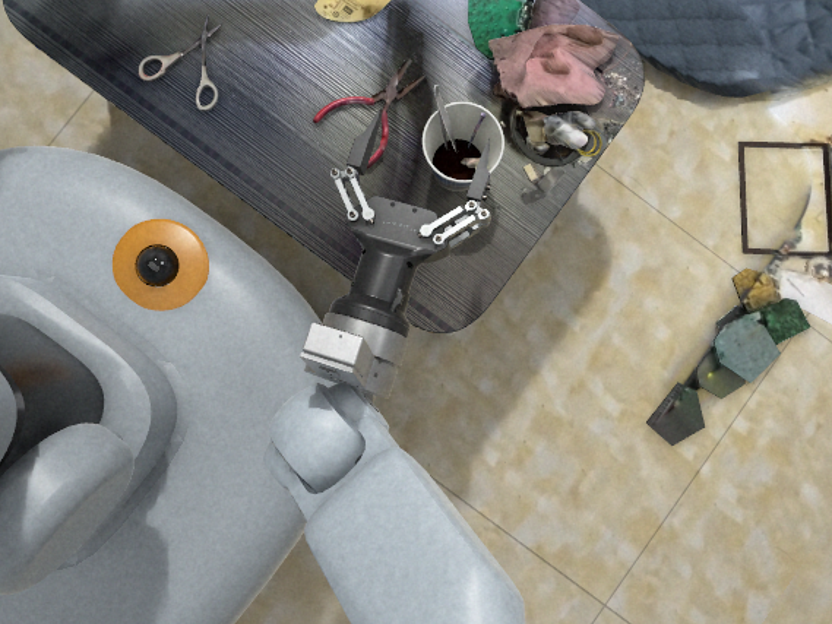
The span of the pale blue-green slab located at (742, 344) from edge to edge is 8.4cm.
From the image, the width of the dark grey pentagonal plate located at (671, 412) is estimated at 6.7cm.
